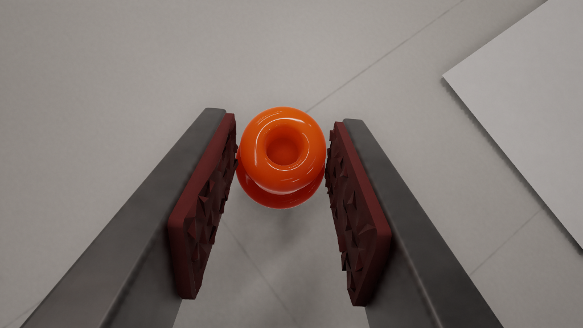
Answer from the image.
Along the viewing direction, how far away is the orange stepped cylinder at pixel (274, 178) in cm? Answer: 5.3 centimetres
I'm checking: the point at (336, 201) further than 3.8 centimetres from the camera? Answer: yes
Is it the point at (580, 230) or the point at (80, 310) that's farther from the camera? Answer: the point at (580, 230)
